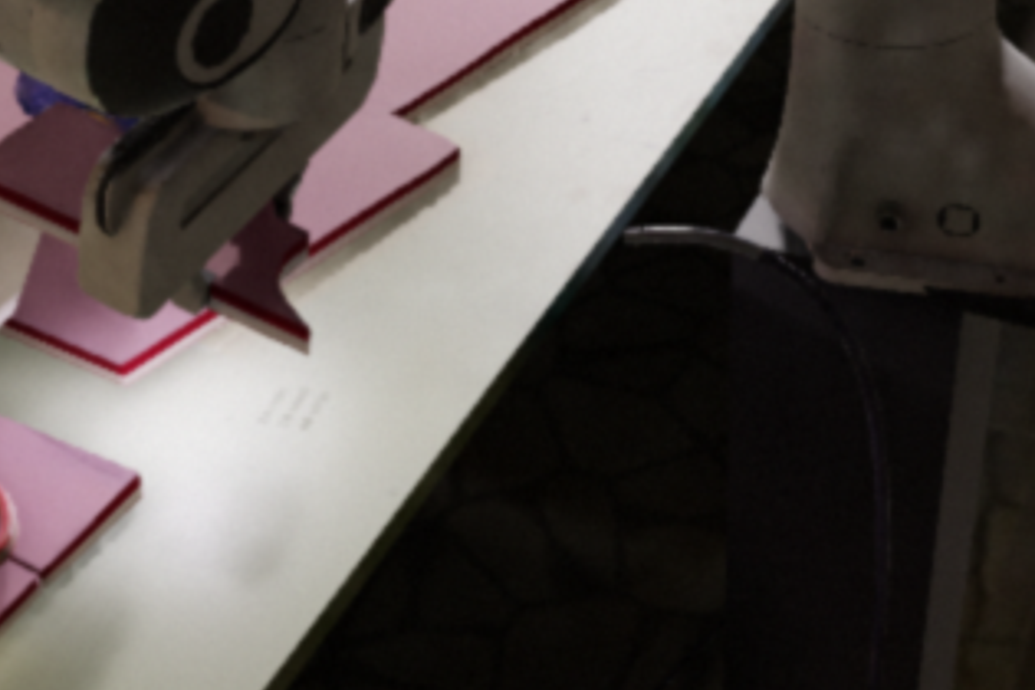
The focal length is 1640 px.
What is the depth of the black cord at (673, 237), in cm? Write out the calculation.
Actual size ≈ 6.9 cm
Opposite edges: (624, 232), (762, 246)
Apparent size = √((762 - 624)² + (246 - 232)²) = 139 px
Distance from the camera = focal length · actual size / apparent size = 1640 · 6.9 / 139 = 81.4 cm
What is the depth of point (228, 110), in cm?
69.1
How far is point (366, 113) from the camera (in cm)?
118.1
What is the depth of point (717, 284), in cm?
236.3
